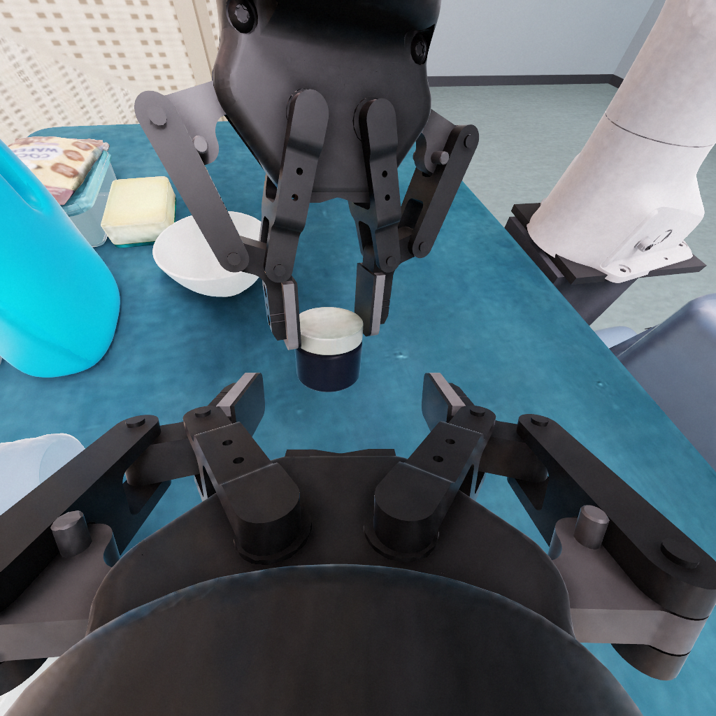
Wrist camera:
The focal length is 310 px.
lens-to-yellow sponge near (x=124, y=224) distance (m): 0.370
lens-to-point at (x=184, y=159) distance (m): 0.106
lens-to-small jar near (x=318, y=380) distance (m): 0.178
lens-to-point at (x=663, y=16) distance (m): 0.283
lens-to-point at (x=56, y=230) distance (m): 0.258
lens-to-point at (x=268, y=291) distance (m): 0.146
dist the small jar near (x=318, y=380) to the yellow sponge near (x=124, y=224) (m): 0.360
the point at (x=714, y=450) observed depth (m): 0.376
